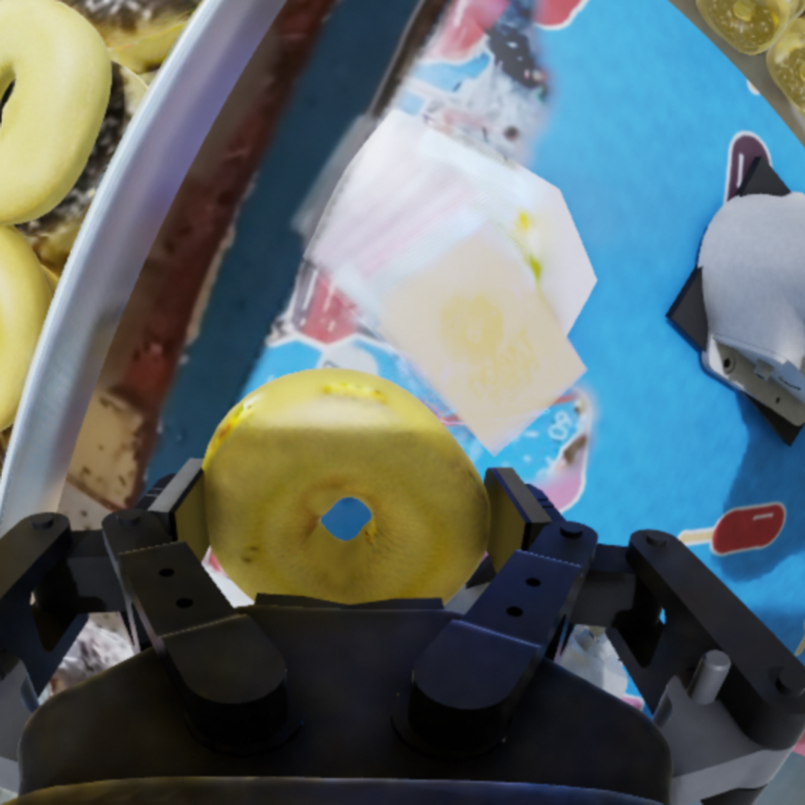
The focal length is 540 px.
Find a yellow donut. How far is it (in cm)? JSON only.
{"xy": [329, 459], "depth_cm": 12.5}
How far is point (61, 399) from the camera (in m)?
0.186
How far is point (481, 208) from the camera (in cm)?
34.9
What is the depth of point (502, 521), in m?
0.126
